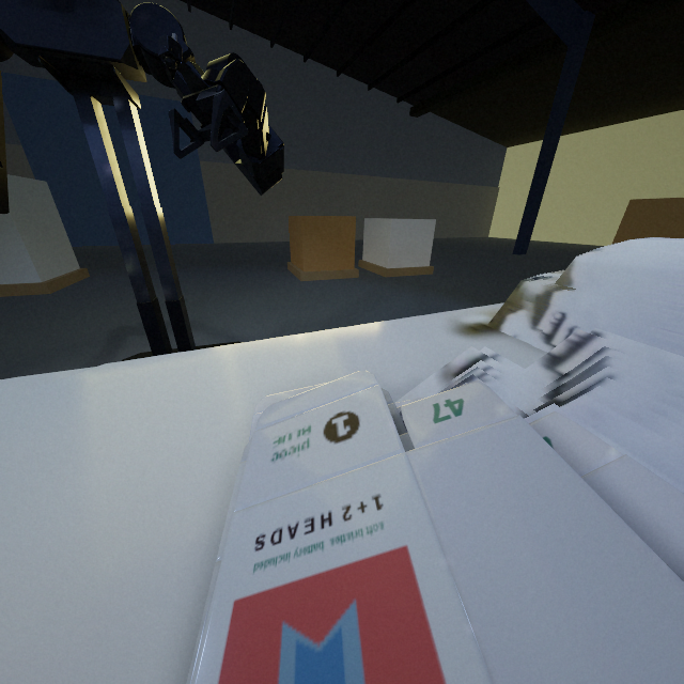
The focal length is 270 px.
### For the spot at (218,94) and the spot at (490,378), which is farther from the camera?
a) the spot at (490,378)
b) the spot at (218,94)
b)

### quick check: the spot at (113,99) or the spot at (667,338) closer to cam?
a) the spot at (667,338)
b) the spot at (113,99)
a)

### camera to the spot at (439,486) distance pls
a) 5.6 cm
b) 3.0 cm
a)

